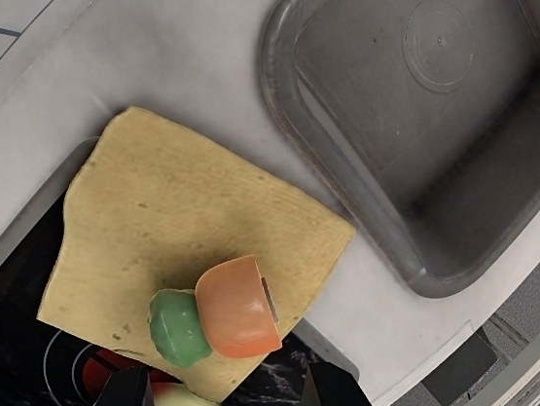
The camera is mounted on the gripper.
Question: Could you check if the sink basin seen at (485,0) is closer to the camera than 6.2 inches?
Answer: no

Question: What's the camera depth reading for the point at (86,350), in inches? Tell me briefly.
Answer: Its depth is about 6.5 inches.

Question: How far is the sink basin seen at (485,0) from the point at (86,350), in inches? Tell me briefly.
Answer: About 12.8 inches.

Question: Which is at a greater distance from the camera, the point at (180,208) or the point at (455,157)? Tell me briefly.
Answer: The more distant is the point at (455,157).

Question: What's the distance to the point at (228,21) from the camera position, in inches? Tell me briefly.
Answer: Roughly 5.5 inches.

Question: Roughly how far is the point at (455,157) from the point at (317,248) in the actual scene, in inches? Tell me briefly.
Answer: ~6.1 inches

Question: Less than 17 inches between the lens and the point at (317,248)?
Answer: yes

